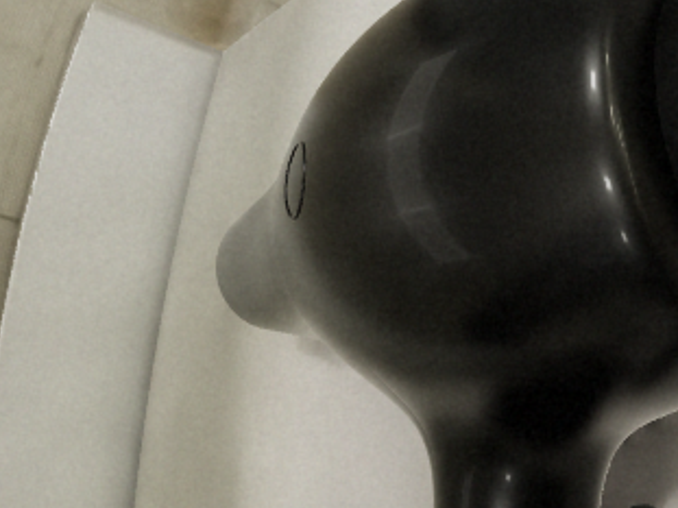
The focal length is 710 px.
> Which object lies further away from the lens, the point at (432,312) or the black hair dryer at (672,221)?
The point at (432,312)
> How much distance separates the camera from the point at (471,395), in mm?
~101 mm
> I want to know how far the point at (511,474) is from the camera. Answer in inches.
~4.3 in
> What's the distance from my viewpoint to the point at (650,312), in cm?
~7.3 cm
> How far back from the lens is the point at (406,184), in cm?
~8.9 cm
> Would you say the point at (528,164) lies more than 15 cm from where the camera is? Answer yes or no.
No
